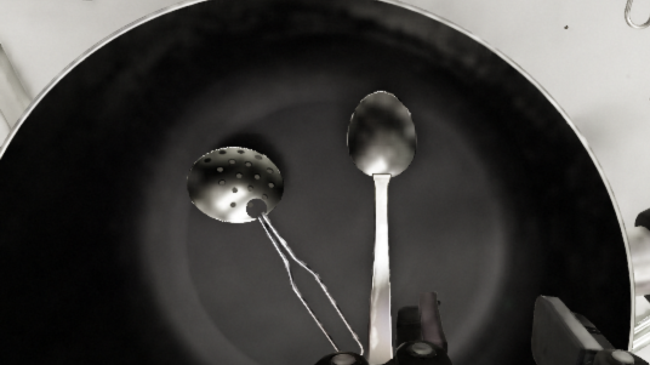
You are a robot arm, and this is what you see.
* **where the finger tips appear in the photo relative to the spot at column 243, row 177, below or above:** Below
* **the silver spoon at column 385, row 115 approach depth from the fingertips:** 98 mm
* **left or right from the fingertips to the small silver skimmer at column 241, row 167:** Left
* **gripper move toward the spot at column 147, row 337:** Left by 167 mm, down by 58 mm and forward by 98 mm
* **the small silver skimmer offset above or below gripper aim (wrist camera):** Up by 37 mm
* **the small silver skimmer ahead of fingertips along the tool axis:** 106 mm
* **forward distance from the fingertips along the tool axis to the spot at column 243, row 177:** 109 mm
